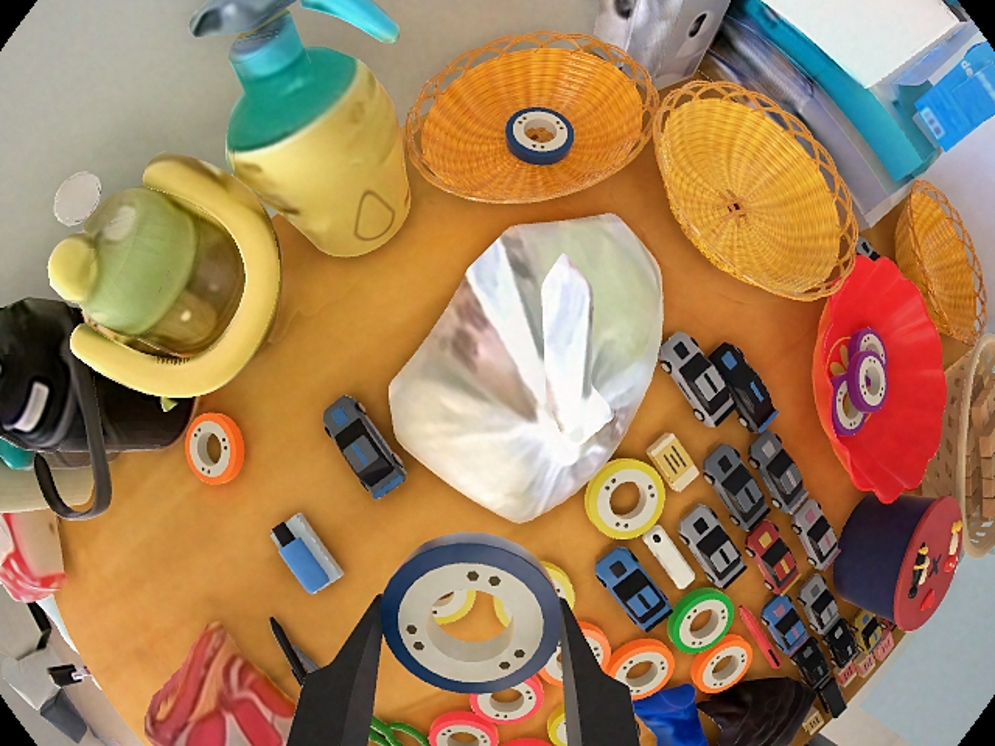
Prompt: How far is it, along the gripper's heading, from the fingertips to the toy car at (x=695, y=376)? Report lengths in cm. A rough figure will do. Leave out the unit.
Response: 15

Prompt: How far from the camera would you say the yellow spray bottle at (x=338, y=142) is? Report lengths in cm. A rough figure will do. Leave out the unit.
Response: 16

Prompt: Measured only along the gripper's pointing direction, how far away from the fingertips is the round tin at (x=874, y=557)? Report lengths in cm. A rough figure will do. Leave out the unit.
Response: 5

Prompt: Is the red wavy plate at (x=919, y=403) located on the left relative to the gripper in this image? True or false?
Response: false

Prompt: do i go right to grab the orange tape roll at (x=204, y=429)? True or false?
Response: false

Prompt: 57 centimeters forward along the gripper axis — would that still leave it short of the oval yellow basket at (x=468, y=132)? True or false?
Response: false

Prompt: how much left or right till im lined up with the round tin at (x=874, y=557)
Report lengths in cm. A rough figure will do. Leave out the unit. Positive means right.
Response: 30

Prompt: Does the oval yellow basket at (x=468, y=132) lie on the left-hand or right-hand side of the gripper?
Response: left

